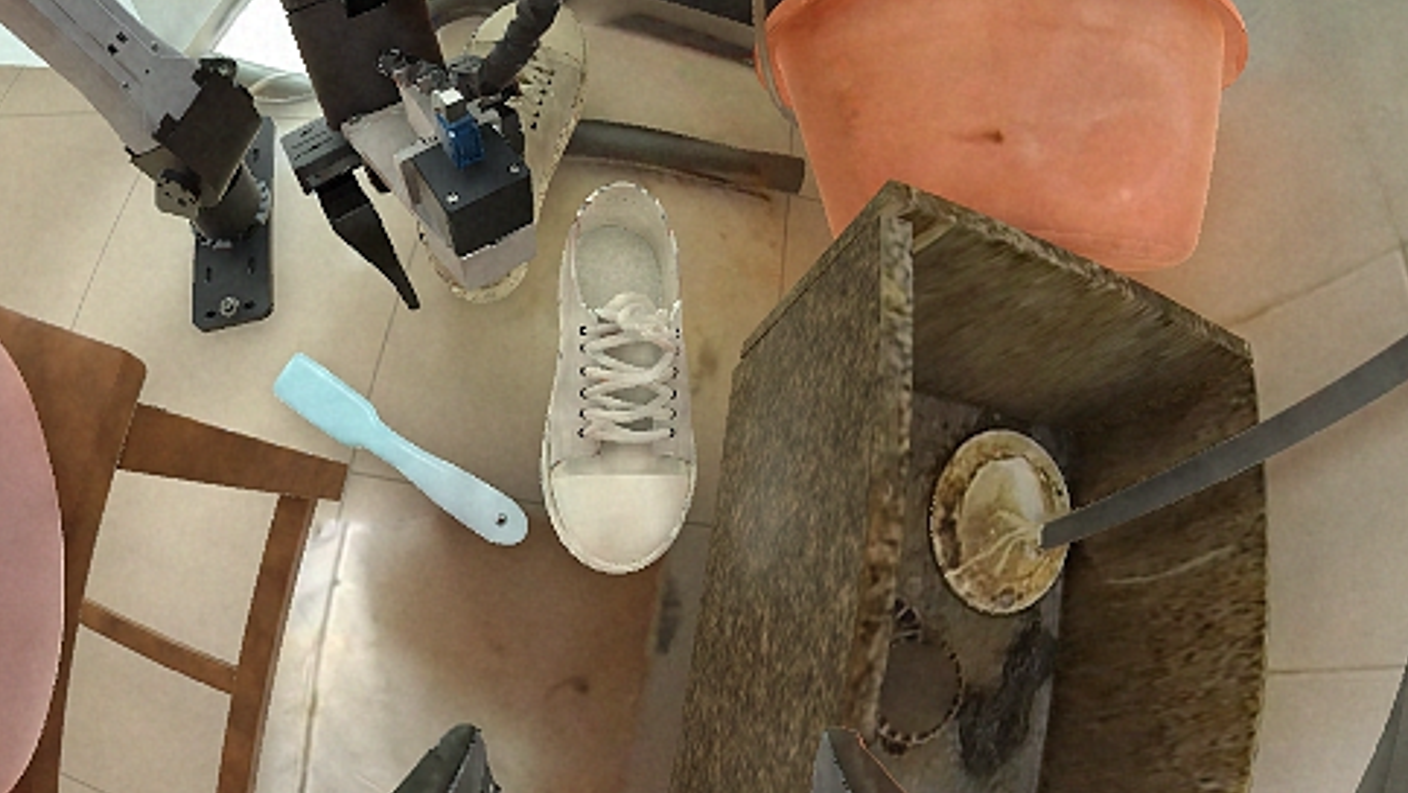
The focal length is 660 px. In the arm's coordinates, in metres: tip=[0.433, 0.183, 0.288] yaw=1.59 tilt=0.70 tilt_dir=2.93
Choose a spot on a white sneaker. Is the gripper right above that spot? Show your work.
White sneaker: at (613, 383)
Spot straight below the gripper: (552, 618)
Gap right in the picture: about 0.028 m
Gap up in the picture: about 0.144 m
Picture right, in the arm's axes = (cos(yaw), sin(yaw)) = (cos(1.59), sin(1.59)) = (-0.019, 1.000)
Picture up, in the arm's axes = (-sin(yaw), cos(yaw)) = (-1.000, -0.019)
Move = gap right * picture right + gap up * picture up = 0.028 * (-0.019, 1.000) + 0.144 * (-1.000, -0.019) = (-0.145, 0.025) m
Goal = tip + move = (0.433, 0.183) + (-0.145, 0.025) = (0.288, 0.208) m
Length of the move = sqrt((-0.145)^2 + 0.025^2) = 0.147 m
Lined up (within 0.02 m)? 0.147 >= 0.02, so no
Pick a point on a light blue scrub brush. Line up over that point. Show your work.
Light blue scrub brush: at (333, 409)
Spot straight below the gripper: (552, 618)
Gap right in the picture: about -0.158 m
Gap up in the picture: about 0.133 m
Picture right, in the arm's axes = (cos(yaw), sin(yaw)) = (cos(1.59), sin(1.59)) = (-0.019, 1.000)
Picture up, in the arm's axes = (-sin(yaw), cos(yaw)) = (-1.000, -0.019)
Move = gap right * picture right + gap up * picture up = -0.158 * (-0.019, 1.000) + 0.133 * (-1.000, -0.019) = (-0.130, -0.161) m
Goal = tip + move = (0.433, 0.183) + (-0.130, -0.161) = (0.303, 0.022) m
Length of the move = sqrt((-0.130)^2 + (-0.161)^2) = 0.207 m
Lined up already (within 0.02 m)? 0.207 >= 0.02, so no
